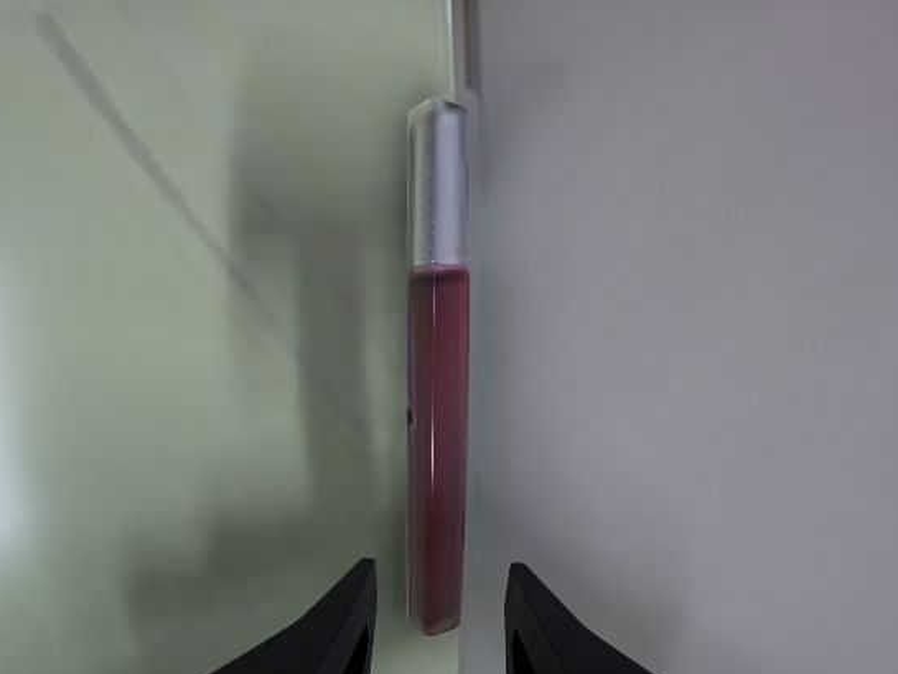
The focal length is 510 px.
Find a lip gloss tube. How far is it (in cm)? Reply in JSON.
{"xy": [437, 320], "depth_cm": 11.4}
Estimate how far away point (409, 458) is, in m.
0.12
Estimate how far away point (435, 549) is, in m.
0.12
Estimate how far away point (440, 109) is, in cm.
10.8
